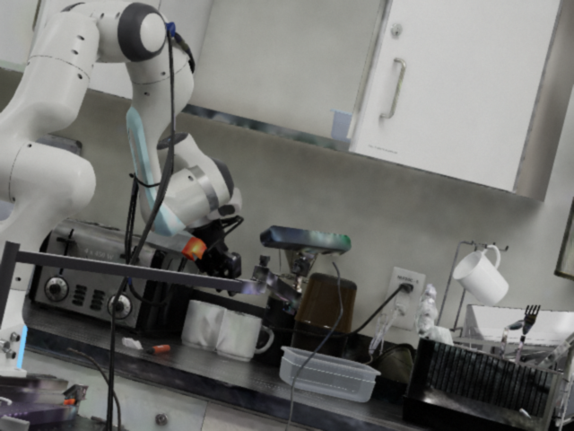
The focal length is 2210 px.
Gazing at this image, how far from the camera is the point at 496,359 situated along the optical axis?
13.006 ft

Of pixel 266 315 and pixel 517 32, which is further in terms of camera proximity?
pixel 266 315

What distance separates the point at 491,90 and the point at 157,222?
663mm

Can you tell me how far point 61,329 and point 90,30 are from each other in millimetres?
666

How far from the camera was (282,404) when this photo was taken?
3.950 metres

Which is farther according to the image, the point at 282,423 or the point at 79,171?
the point at 282,423

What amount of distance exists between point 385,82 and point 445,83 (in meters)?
0.141

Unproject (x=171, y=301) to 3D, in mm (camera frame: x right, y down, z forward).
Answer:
(-235, 175, 4511)

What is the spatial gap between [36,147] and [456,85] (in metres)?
0.794

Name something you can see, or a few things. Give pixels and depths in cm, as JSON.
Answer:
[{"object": "white cup", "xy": [242, 346], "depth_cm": 440.9}]

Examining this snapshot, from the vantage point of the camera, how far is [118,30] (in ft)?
12.577

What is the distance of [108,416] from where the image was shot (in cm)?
355.4

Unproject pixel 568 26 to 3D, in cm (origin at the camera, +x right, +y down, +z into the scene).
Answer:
(53.9, -36.2, 423.3)

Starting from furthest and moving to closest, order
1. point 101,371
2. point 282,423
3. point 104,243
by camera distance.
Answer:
point 104,243, point 282,423, point 101,371

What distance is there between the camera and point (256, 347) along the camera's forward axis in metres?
4.495

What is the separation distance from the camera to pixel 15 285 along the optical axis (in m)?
3.723

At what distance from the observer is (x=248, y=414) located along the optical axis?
3.975 meters

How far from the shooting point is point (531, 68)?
411.6cm
